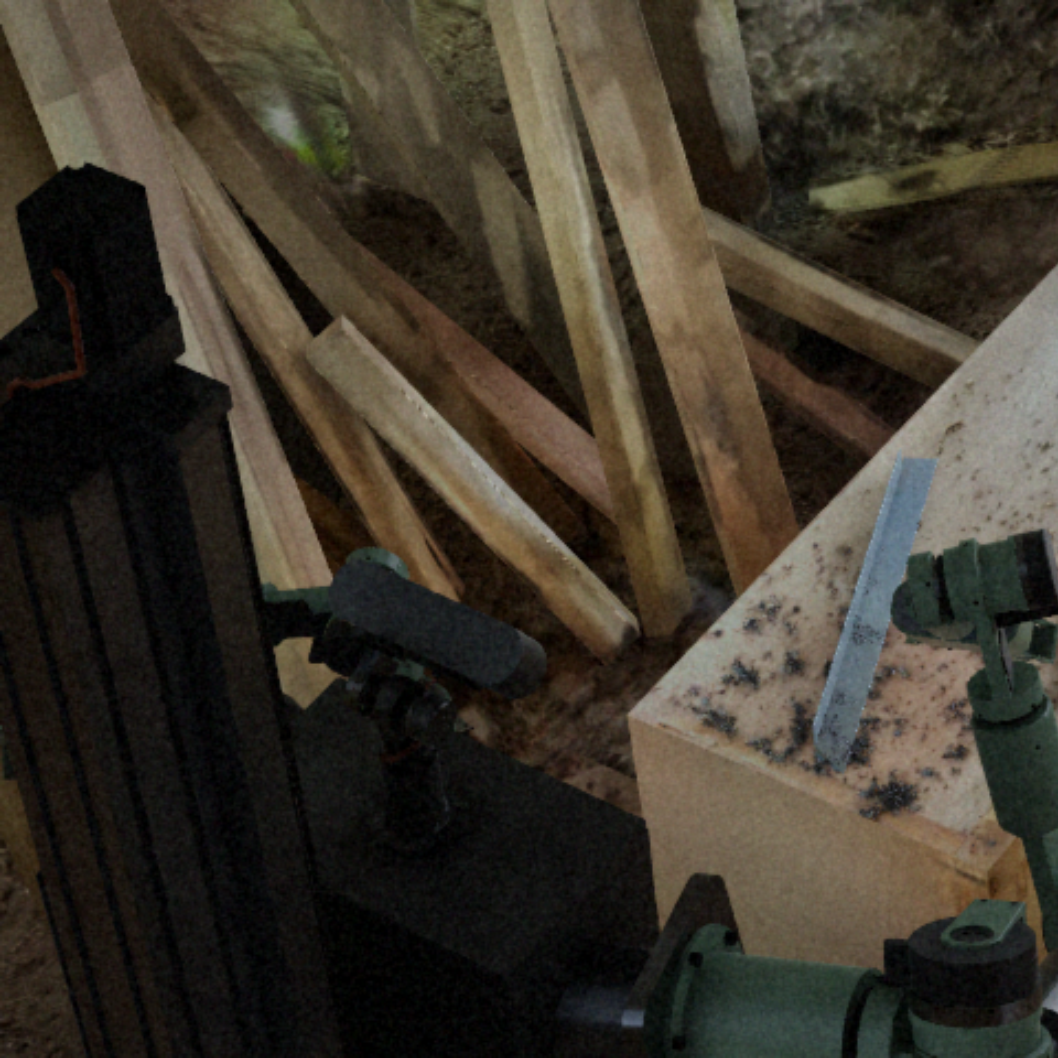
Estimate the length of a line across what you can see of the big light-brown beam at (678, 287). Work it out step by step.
Physical span ≈ 7.8 cm
Edge pixels: (641, 299), (720, 274)
Span in the image = √((720 − 641)² + (299 − 274)²) = 83 px
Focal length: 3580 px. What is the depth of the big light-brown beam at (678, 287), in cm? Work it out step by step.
Depth = focal length × physical span / span in the image = 3580 × 7.8 / 83 = 336.4 cm
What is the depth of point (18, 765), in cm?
210.1
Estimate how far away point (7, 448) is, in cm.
195.3
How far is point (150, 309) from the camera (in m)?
1.950
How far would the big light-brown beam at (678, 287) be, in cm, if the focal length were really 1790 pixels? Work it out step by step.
Depth = focal length × physical span / span in the image = 1790 × 7.8 / 83 = 168.2 cm
